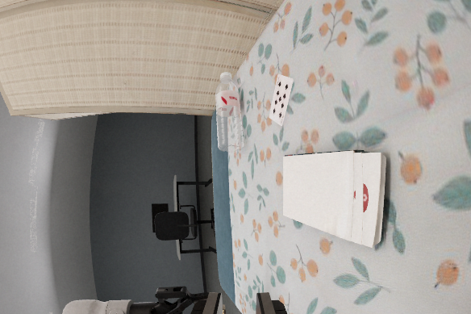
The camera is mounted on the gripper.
Before grasping the clear plastic water bottle near (231, 124), what lateral and vertical alignment move is needed?
0.018m to the left / 0.197m up

Before grasping the surface at (310, 216), what lateral and vertical alignment move is needed?
0.091m to the right / 0.023m up

Before grasping the surface at (404, 219), what lateral and vertical alignment move is needed?
0.151m to the right / 0.034m up

How far forward, along the gripper's axis, is the clear plastic water bottle near (231, 124) from the tips of the jaws?
0.402m

